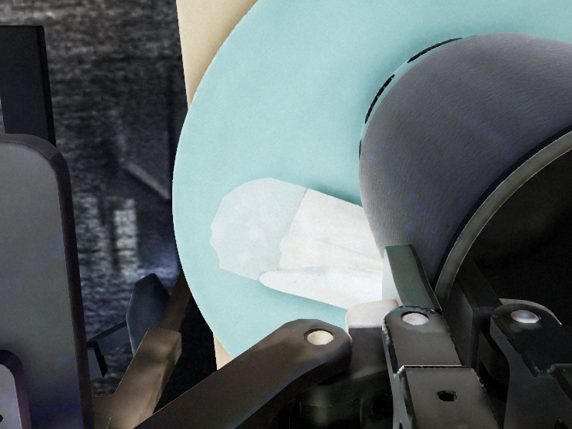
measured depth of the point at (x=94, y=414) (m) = 0.40
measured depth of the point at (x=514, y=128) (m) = 0.14
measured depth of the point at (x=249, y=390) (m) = 0.10
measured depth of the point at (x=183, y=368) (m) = 1.25
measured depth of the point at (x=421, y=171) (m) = 0.17
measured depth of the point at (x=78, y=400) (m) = 0.38
